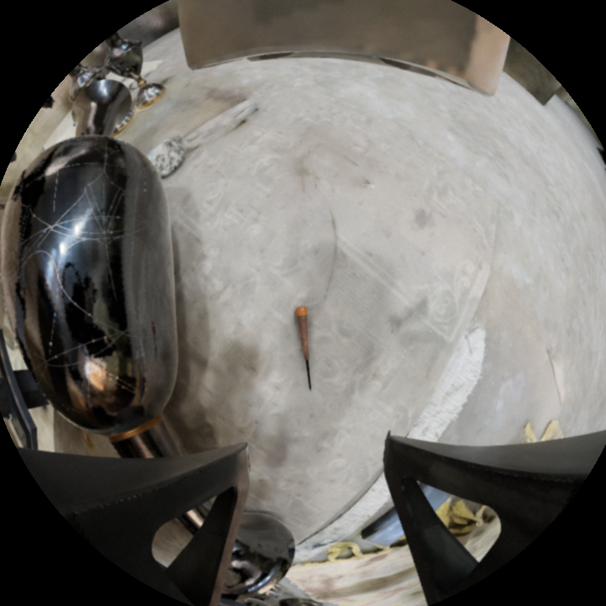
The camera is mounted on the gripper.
The front-to-back separation from the spot at pixel (126, 436) back to the striped floor rug at (355, 550) is 8.7 cm.
Measured from the camera, the dark black vase at (76, 320) is 9.7 cm away.
Measured point to point, the striped floor rug at (355, 550) and the dark black vase at (76, 320) are 50.4 cm apart.
distance from the spot at pixel (401, 153) to the spot at pixel (276, 494) is roughly 55.1 cm
The distance from the spot at pixel (126, 436) to the spot at pixel (179, 231) is 26.7 cm.
